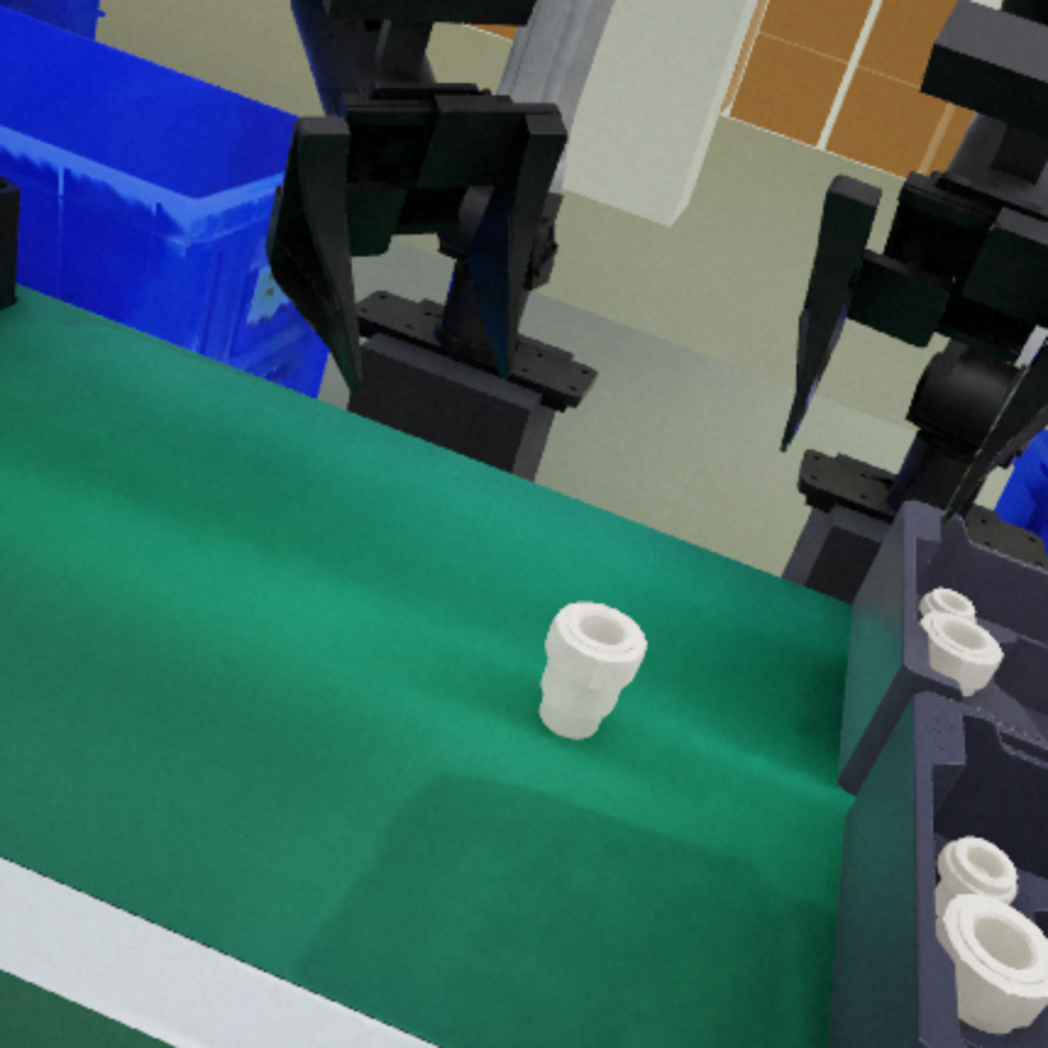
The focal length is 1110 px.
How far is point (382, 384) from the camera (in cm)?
86.0
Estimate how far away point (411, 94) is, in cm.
48.9
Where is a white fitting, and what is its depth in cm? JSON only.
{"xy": [577, 707], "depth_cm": 51.8}
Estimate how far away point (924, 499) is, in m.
0.838
